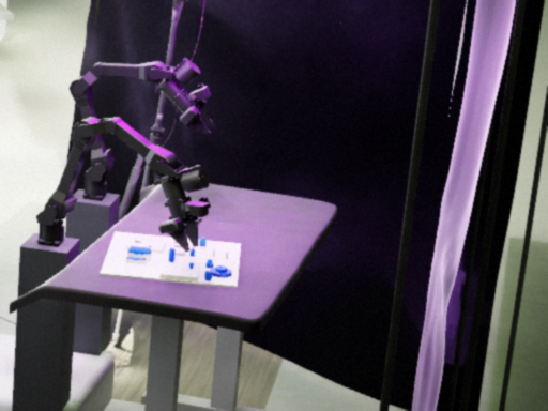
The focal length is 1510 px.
**The surface at x=454, y=216 from the surface at x=318, y=219, distance?**
About 0.54 meters.

**Who's farther from the camera here, the surface at x=489, y=245 or the surface at x=415, y=391?**
The surface at x=415, y=391.

**Say the depth of the surface at x=448, y=408.**
About 5.09 meters.

**From the surface at x=448, y=408, how far is the surface at x=489, y=245?**
About 1.69 meters.

**Check whether the distance from the camera to the surface at x=454, y=216 is below 8.9 meters. Answer yes or no.**
Yes.

**Which is nearest the camera out of the surface at x=106, y=275 and the surface at x=532, y=396?**
The surface at x=106, y=275.

**Between the surface at x=415, y=391 and the surface at x=532, y=396, what's the distance?**
About 0.92 meters.

